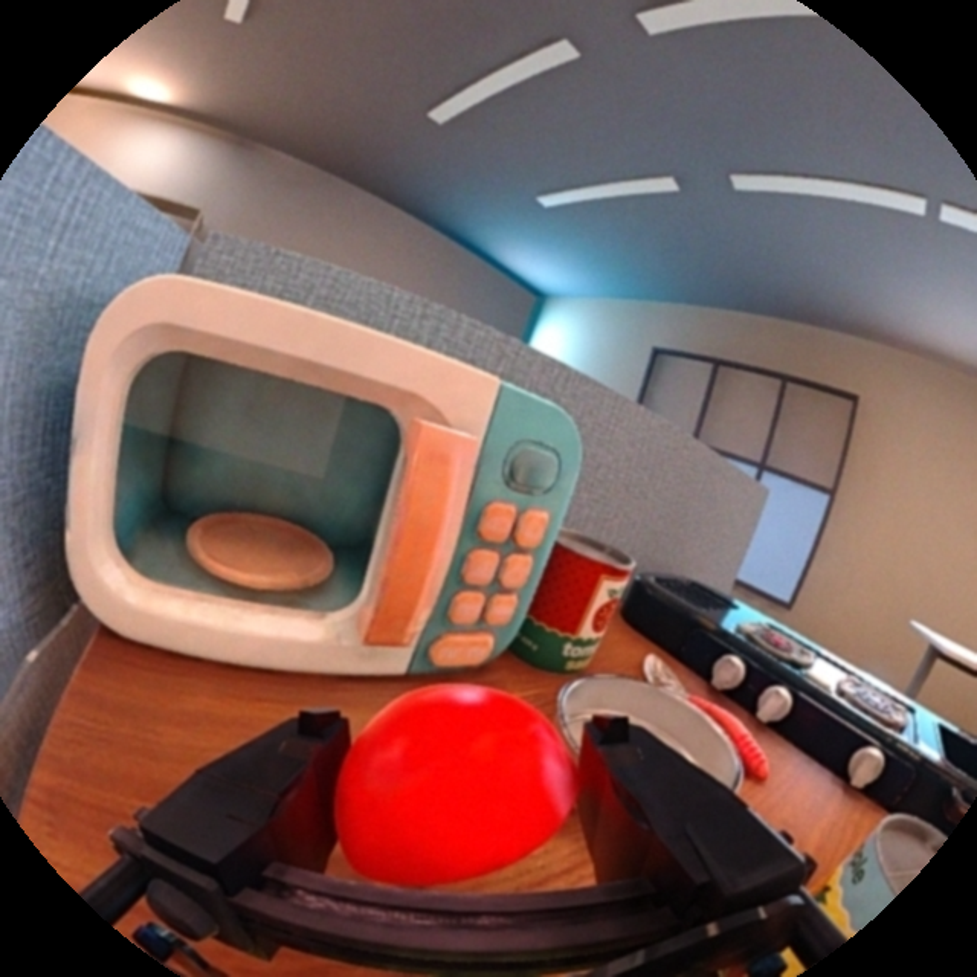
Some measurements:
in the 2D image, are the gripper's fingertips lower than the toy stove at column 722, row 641 Yep.
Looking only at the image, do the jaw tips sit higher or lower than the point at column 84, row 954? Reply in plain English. The jaw tips are higher in the image.
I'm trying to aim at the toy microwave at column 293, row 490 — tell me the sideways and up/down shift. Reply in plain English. Before approaching the toy microwave, the arm must first move 7 cm to the left and 6 cm up.
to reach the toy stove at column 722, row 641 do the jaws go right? Yep
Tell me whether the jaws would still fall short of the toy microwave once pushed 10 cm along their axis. Nope
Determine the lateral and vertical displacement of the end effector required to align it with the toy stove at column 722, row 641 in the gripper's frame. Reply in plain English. The alignment correction needed for the toy stove at column 722, row 641 in the gripper's frame is 19 cm to the right and 5 cm down.
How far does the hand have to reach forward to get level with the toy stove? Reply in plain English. Measured along the approach axis, the fingertips are short of the toy stove by 20 cm.
